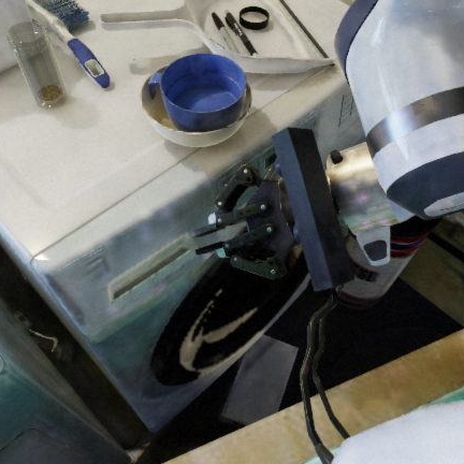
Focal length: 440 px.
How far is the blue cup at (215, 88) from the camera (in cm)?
55.9
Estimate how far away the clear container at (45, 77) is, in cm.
55.0
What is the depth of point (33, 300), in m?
1.543
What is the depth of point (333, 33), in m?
0.746
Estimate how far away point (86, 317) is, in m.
0.552
